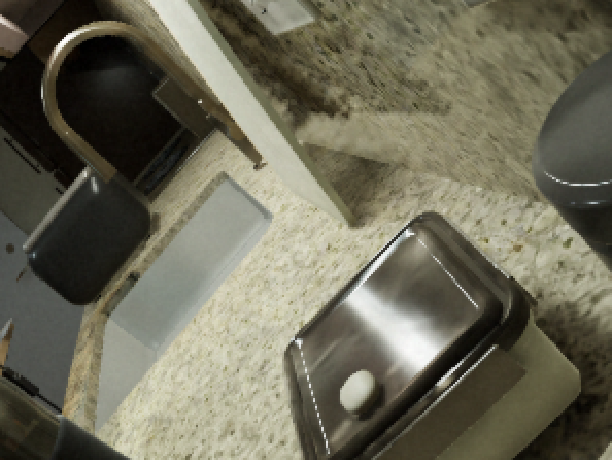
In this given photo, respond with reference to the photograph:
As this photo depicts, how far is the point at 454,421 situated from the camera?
0.712ft

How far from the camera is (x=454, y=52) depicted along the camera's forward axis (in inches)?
10.63

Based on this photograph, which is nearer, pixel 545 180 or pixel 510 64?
pixel 545 180

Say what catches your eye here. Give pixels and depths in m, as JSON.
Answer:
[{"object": "white board", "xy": [297, 153], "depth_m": 0.514}, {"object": "food container", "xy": [437, 322], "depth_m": 0.240}]

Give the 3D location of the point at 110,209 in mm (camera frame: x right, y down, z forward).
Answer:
(-428, -37, 1283)

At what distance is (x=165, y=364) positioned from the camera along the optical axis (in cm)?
69.7

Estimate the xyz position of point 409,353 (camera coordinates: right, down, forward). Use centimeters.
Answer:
(4.1, 5.1, 24.2)

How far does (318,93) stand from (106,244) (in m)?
0.881

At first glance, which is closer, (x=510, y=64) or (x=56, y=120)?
(x=510, y=64)

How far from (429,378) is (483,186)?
0.749 ft

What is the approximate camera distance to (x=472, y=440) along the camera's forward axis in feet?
0.762

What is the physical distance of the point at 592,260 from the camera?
28.8cm

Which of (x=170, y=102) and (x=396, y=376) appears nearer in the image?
(x=396, y=376)

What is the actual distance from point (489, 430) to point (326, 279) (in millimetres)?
296

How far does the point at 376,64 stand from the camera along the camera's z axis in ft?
1.208

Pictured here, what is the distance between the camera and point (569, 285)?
0.291 meters

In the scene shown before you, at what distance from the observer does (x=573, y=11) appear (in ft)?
0.571

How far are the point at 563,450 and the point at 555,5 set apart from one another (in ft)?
0.589
